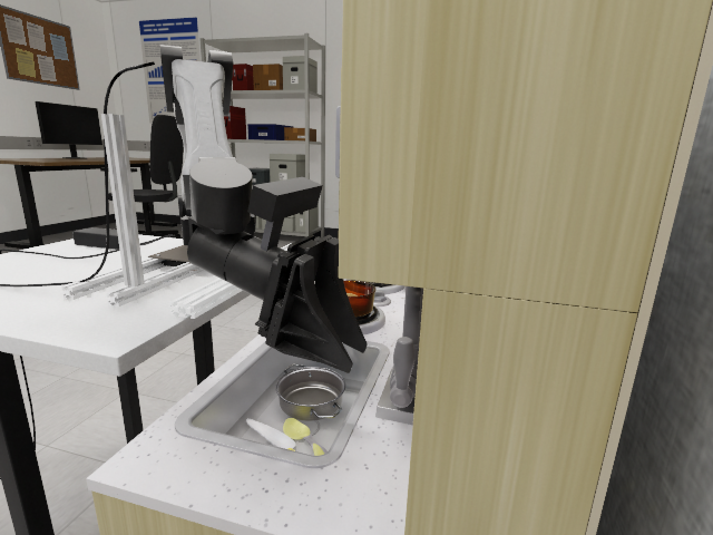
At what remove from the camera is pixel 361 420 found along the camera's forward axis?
441mm

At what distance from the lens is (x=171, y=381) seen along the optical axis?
5.177 feet

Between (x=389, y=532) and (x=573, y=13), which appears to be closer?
(x=573, y=13)

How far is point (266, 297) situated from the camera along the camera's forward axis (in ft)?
1.282

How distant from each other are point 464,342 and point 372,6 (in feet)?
0.586

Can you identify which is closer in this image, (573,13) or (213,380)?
(573,13)

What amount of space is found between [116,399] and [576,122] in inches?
66.44

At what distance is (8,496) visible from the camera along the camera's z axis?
630mm

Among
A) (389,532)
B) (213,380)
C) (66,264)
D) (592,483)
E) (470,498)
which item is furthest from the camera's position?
(66,264)

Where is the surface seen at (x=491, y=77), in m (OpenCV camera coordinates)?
(0.063, -0.089, 0.189)

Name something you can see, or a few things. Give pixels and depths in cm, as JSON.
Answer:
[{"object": "yellow handled knife", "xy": [274, 434], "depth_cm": 50.4}, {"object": "silver metal pot", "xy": [310, 386], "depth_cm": 61.7}, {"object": "tap lever", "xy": [400, 358], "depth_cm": 40.2}]

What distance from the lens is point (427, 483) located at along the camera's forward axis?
0.258 metres

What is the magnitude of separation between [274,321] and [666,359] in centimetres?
34.0

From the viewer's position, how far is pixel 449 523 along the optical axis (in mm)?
261

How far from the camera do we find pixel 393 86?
20.2cm

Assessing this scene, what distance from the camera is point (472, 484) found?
9.80 inches

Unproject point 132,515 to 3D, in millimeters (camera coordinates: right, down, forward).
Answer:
(-194, 214, 350)

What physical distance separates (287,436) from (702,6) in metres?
0.517
